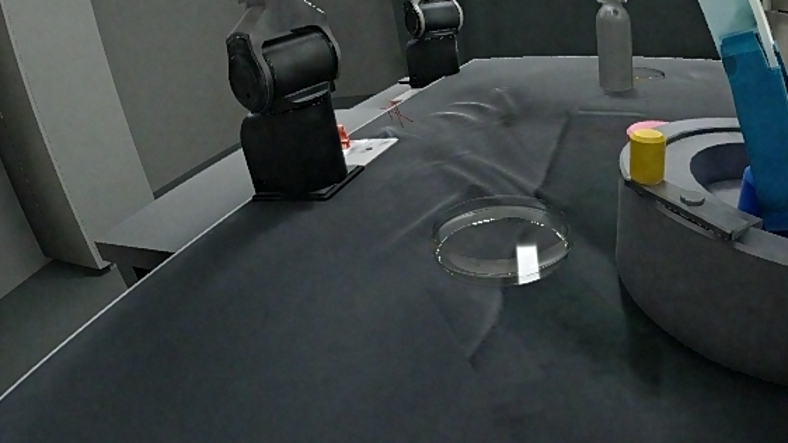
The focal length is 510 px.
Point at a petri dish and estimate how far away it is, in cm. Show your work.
Position in the image: (477, 233)
Edges: (429, 241), (573, 241)
Apparent size = 573 − 429 = 144 px
True size ≈ 9.2 cm
Distance from the camera = focal length × true size ÷ apparent size = 510 × 9.2 ÷ 144 = 32.6 cm
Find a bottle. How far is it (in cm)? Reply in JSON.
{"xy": [619, 23], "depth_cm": 57.7}
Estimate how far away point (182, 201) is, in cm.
56.5
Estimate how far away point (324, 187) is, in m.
0.47
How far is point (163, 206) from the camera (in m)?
0.56
